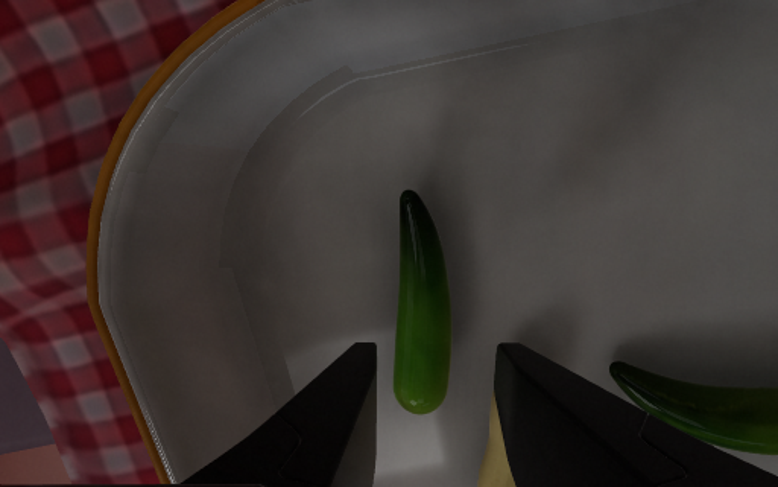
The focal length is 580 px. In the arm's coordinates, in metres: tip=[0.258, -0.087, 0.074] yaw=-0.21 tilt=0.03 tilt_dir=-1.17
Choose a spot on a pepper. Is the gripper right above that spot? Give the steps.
Pepper: at (417, 247)
Going straight down, the gripper lands at: (428, 337)
Offset right in the image ~ -0.003 m
Offset up in the image ~ 0.020 m
Image right, in the arm's axes = (cos(yaw), sin(yaw)) = (cos(-0.21), sin(-0.21)) = (0.978, -0.208)
Image up, in the arm's axes = (-sin(yaw), cos(yaw)) = (0.208, 0.978)
Move = offset right * image right + offset up * image up = -0.003 * (0.978, -0.208) + 0.020 * (0.208, 0.978) = (0.001, 0.020) m
Target = tip + move = (0.258, -0.087) + (0.001, 0.020) = (0.259, -0.067) m
Distance to move = sqrt(0.001**2 + 0.020**2) = 0.02002 m
Lined up (within 0.02 m)? 0.02002 >= 0.02, so no
